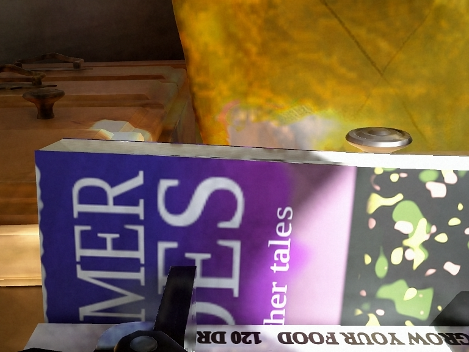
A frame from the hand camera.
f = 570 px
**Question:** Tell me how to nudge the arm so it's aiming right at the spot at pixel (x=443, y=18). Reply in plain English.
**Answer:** About 10.4 cm right and 7.3 cm up.

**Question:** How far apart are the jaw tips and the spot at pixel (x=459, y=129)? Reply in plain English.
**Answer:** roughly 27.0 cm

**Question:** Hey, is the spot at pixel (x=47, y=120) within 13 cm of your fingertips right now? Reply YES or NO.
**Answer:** NO

